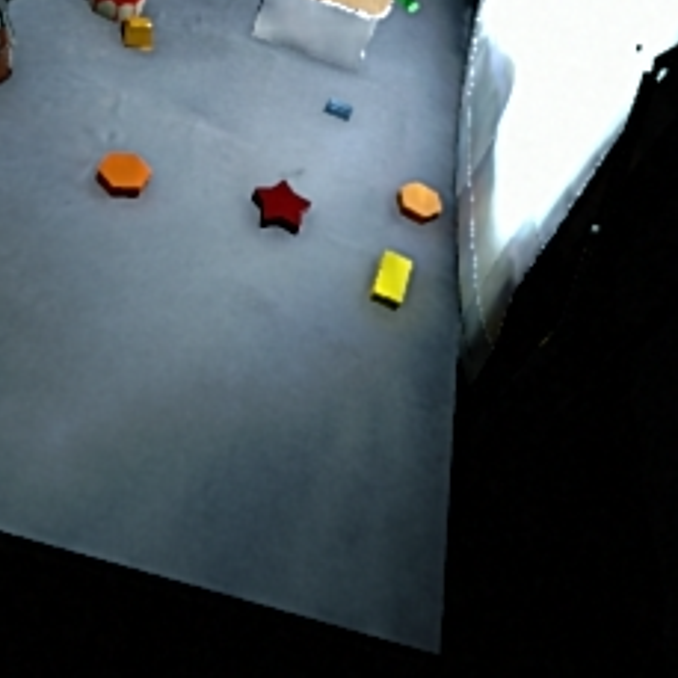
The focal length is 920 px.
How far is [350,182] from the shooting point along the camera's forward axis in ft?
3.319

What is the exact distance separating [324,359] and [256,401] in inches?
3.27

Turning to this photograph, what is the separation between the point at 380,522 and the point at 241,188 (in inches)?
14.61

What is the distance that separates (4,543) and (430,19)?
0.914m

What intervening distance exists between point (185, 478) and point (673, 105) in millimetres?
503

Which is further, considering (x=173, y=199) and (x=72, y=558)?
(x=173, y=199)

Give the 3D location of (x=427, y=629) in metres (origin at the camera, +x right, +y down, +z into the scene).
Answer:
(0.067, 0.216, 0.747)

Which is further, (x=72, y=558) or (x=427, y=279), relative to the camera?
(x=427, y=279)

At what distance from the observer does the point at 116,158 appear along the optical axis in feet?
2.929

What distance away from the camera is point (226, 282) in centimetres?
87.2

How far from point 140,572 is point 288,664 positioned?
0.343 m

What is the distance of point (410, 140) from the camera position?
1090mm

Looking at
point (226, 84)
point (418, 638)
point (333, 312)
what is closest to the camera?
point (418, 638)

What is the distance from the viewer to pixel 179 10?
1090 millimetres

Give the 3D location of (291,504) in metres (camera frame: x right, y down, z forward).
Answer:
(-0.038, 0.128, 0.767)

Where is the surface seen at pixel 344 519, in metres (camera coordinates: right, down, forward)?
(0.004, 0.141, 0.775)

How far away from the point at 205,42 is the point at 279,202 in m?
0.275

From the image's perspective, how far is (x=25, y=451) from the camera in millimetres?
716

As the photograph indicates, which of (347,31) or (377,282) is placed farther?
(347,31)

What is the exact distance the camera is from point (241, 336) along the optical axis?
0.843 meters

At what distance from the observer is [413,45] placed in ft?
3.987

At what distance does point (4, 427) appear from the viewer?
2.364ft

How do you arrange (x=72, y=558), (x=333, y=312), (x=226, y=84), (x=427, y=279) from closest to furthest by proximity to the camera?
1. (x=72, y=558)
2. (x=333, y=312)
3. (x=427, y=279)
4. (x=226, y=84)
